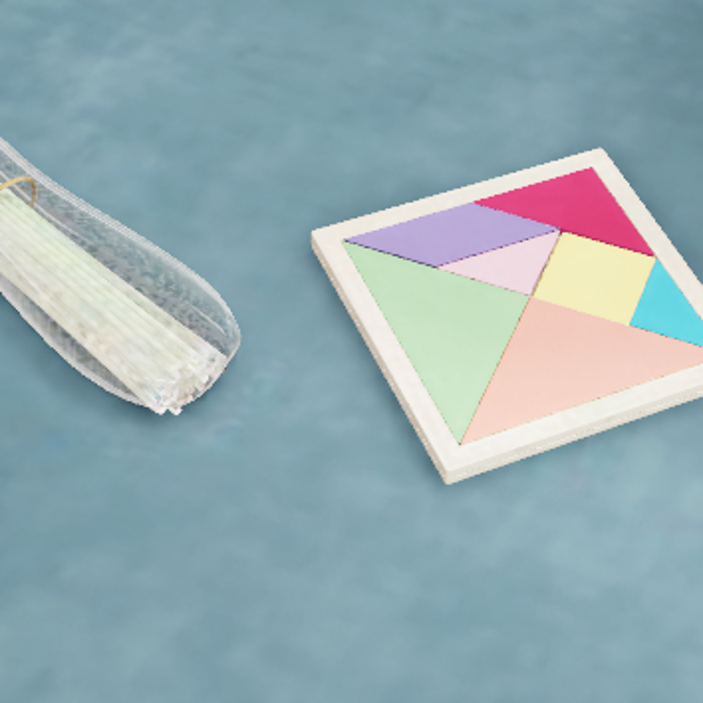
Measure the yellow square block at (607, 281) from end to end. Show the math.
Actual size: about 3.5 cm
Opposite edges: (548, 264), (641, 291)
Size in the image = sqrt((641 - 548)^2 + (291 - 264)^2) = 97 px
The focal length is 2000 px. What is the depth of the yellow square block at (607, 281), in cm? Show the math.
Distance = focal length * actual size / size in the image = 2000 * 3.5 / 97 = 72.2 cm
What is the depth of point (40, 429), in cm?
65.2
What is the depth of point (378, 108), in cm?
77.3
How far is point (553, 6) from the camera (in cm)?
82.5
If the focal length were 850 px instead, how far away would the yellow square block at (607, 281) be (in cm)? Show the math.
Distance = focal length * actual size / size in the image = 850 * 3.5 / 97 = 30.7 cm
